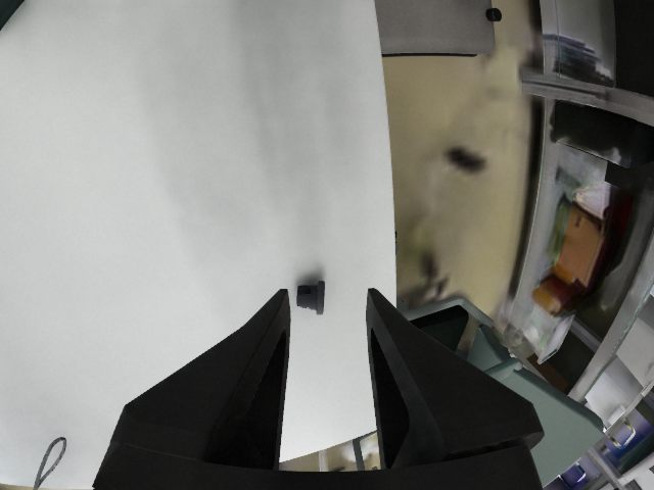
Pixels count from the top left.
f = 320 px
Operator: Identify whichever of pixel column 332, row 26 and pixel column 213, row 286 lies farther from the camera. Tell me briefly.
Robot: Pixel column 213, row 286, by depth.
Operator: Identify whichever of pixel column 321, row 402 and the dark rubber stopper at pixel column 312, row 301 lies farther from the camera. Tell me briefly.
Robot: Pixel column 321, row 402, by depth.
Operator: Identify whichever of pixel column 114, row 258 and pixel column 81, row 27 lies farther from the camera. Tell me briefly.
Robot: Pixel column 114, row 258, by depth.
